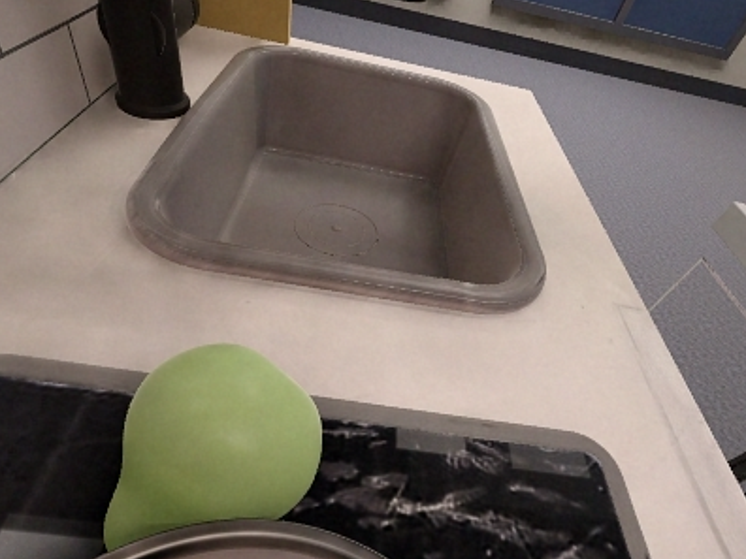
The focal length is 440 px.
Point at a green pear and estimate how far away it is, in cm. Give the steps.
Pixel: (219, 415)
Opposite edges: (187, 350), (219, 519)
Span in pixels = sqrt((219 - 187)^2 + (519 - 350)^2) = 172 px
True span ≈ 3.3 cm
Distance from the camera = focal length * true span / span in pixels = 440 * 3.3 / 172 = 8.4 cm
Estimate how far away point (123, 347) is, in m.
0.14
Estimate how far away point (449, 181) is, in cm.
33.6
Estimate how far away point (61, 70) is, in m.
0.20
